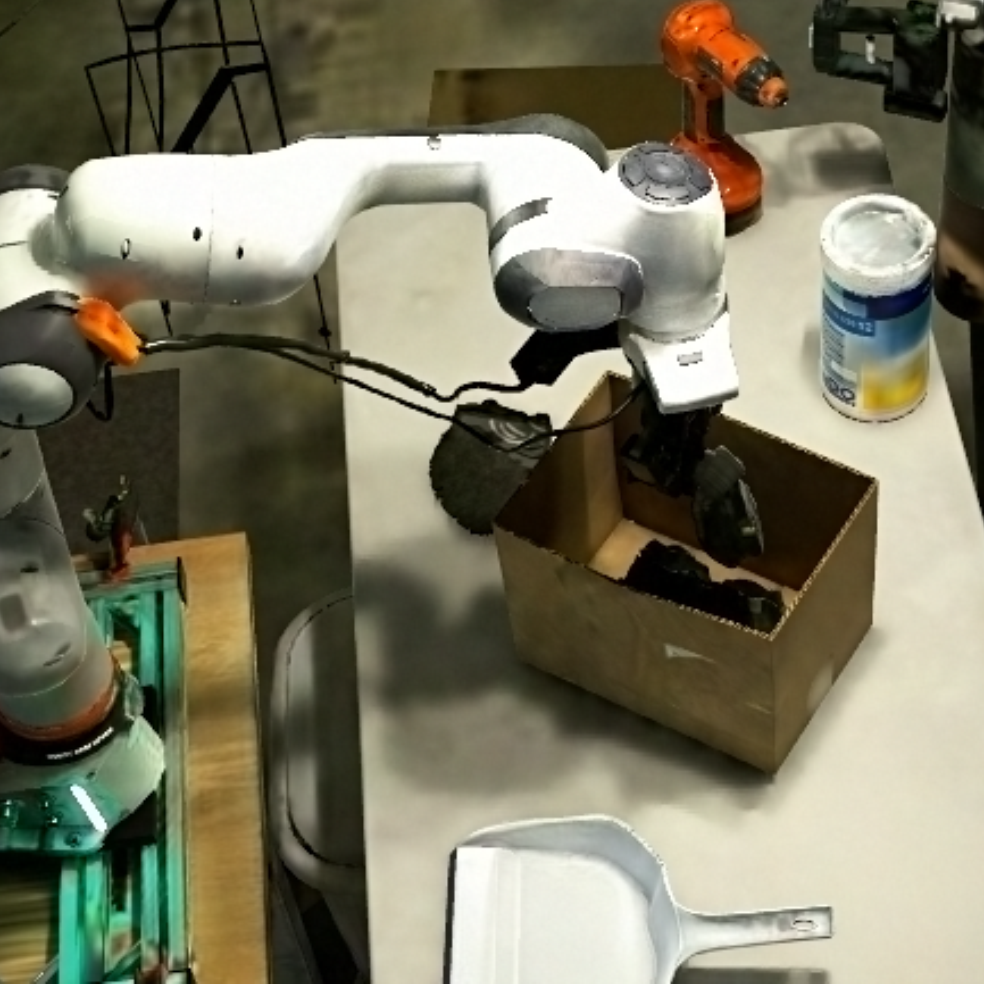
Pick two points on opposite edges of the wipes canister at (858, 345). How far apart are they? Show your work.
Actual size ≈ 10.4 cm
Edges: (820, 345), (929, 345)
Size in the image = 929 − 820 = 109 px
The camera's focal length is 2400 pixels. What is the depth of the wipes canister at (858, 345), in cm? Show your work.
Depth = focal length × actual size / size in the image = 2400 × 10.4 / 109 = 229.0 cm
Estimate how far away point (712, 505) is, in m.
2.004
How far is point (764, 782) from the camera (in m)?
2.123
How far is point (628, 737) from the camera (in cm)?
216.4
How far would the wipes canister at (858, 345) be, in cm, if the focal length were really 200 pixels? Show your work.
Depth = focal length × actual size / size in the image = 200 × 10.4 / 109 = 19.1 cm
